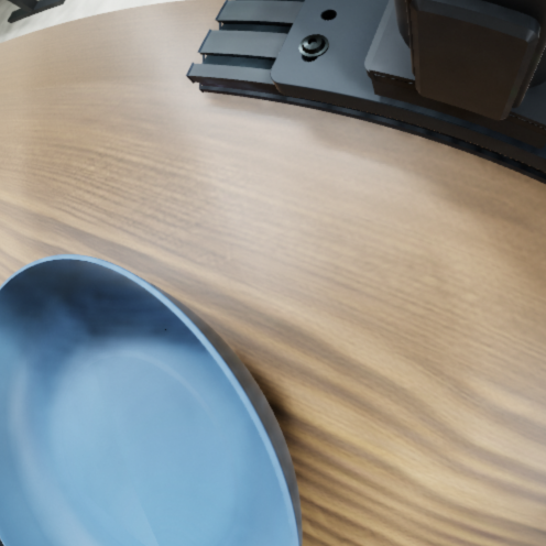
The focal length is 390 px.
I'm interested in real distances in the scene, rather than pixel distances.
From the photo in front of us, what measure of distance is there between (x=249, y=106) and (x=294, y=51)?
39 millimetres

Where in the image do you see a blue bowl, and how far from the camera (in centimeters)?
[166, 437], 16.4 centimeters

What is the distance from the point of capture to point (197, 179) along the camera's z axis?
0.576ft

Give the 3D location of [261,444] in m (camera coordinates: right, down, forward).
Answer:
(-0.005, 0.068, 0.146)

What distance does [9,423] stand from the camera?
0.187 metres

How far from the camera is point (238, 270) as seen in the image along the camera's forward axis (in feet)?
0.538

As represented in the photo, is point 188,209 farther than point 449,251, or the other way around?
point 188,209

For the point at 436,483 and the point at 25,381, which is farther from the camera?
the point at 25,381

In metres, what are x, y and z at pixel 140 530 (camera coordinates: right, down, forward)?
(-0.073, 0.133, 0.167)

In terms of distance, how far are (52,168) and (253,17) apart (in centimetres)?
15.1

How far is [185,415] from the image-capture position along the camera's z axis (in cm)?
16.2

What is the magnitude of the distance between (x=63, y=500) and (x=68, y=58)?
29.5cm

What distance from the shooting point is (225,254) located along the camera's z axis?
0.167m

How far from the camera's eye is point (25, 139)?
23.4 cm

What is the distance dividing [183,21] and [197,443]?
225 millimetres

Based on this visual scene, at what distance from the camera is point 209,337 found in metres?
0.116

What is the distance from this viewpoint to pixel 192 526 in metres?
0.156

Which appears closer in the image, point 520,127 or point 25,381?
point 520,127
